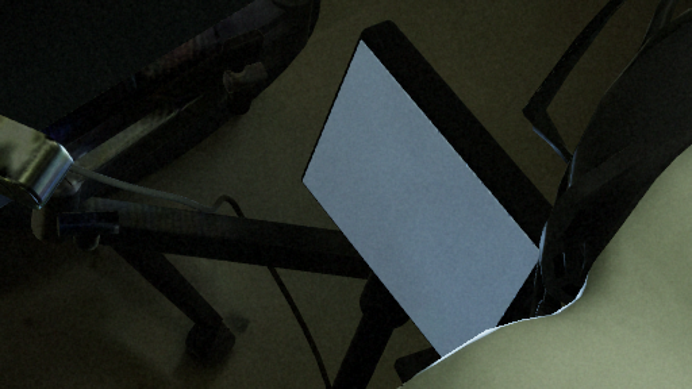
which is nearer, the spot at <118, 151> or the spot at <250, 309>
Answer:
the spot at <118, 151>
Determine the distance from the spot at <356, 37> to the spot at <614, 180>. Round it. Don't use digits.
Answer:
two hundred four centimetres
What's the camera's distance to the spot at <614, 180>? Round it. Don't use digits.
Answer:
forty-two centimetres
distance the spot at <285, 95> and the spot at <150, 79>
Round it. Don't use digits.
Answer:
one hundred twenty-nine centimetres
